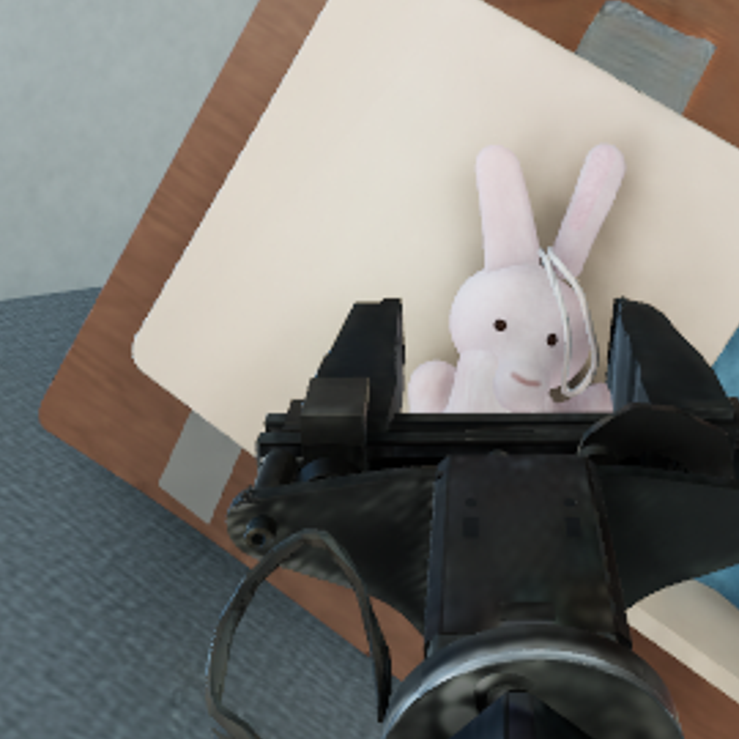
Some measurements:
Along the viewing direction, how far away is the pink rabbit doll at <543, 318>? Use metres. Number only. 0.209
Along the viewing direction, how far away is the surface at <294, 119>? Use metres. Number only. 0.246
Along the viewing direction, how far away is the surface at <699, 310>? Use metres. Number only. 0.218
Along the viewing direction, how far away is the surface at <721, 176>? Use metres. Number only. 0.209
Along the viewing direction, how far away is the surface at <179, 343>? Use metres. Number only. 0.271
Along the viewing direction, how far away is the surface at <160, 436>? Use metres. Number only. 0.399
